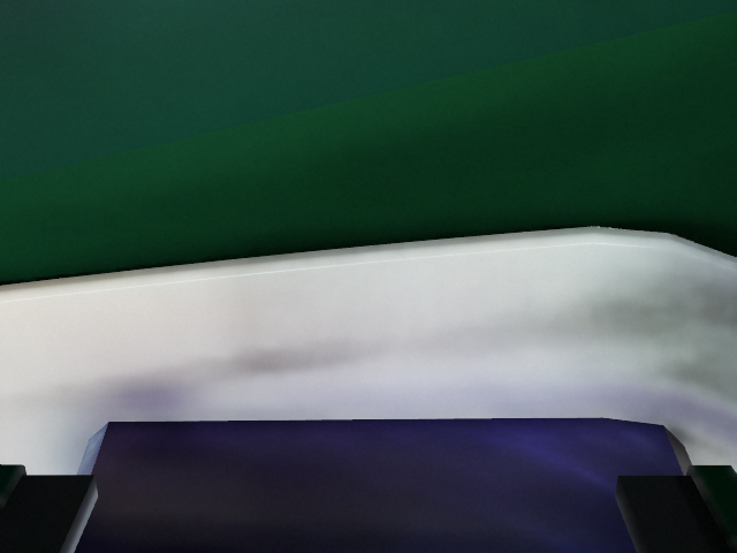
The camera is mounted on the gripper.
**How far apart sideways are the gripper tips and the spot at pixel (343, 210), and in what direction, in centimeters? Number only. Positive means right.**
-0.2

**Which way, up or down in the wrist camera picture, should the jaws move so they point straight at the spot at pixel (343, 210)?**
up

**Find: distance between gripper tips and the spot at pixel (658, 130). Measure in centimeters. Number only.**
6.6

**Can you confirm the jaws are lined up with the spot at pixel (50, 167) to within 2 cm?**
No

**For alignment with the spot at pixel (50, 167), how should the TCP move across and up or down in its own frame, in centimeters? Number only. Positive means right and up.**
(-4.3, 2.9)

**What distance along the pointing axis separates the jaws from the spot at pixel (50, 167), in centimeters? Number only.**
3.9

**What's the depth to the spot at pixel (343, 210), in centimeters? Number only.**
12.4

